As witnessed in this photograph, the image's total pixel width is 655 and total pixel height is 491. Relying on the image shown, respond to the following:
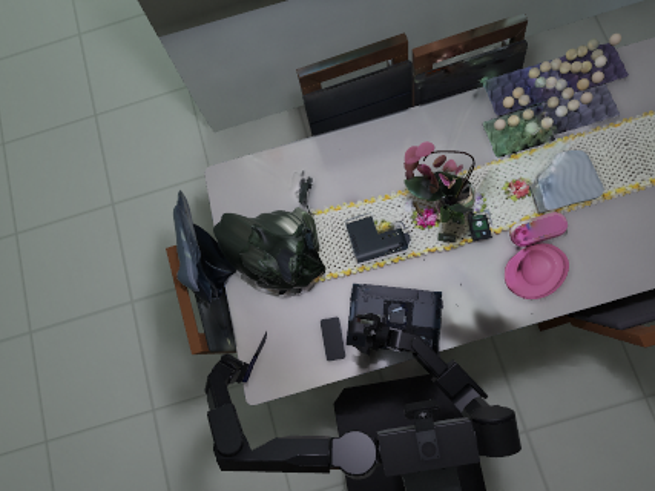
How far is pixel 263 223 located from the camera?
2113mm

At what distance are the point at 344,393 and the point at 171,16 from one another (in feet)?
6.000

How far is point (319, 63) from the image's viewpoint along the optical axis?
2240mm

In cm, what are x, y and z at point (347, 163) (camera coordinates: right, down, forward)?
(8.3, -34.6, 234.9)

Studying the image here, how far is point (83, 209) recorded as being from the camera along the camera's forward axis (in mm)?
3215

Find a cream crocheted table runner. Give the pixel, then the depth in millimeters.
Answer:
(640,143), 2282 millimeters

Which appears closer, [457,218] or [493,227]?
[457,218]

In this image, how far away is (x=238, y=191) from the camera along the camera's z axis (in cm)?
235.2

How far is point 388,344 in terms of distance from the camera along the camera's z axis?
197.9cm

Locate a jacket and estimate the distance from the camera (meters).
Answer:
[207,258], 2.244 meters

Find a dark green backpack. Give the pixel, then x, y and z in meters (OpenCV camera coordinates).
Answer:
(264, 258), at (-0.231, 0.048, 2.039)

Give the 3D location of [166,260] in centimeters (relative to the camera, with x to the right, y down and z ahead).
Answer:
(-90.7, 8.2, 310.5)

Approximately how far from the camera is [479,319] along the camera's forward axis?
2156mm

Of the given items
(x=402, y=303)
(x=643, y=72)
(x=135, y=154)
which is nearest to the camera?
(x=402, y=303)

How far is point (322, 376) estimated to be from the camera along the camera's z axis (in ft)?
7.029

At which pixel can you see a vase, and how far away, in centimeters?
(447, 201), 206.5 centimeters

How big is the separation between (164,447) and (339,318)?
1.347 meters

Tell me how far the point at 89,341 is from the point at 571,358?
253.7 cm

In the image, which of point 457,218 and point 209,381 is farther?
point 457,218

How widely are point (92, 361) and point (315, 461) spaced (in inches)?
74.61

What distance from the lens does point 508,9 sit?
297.1cm
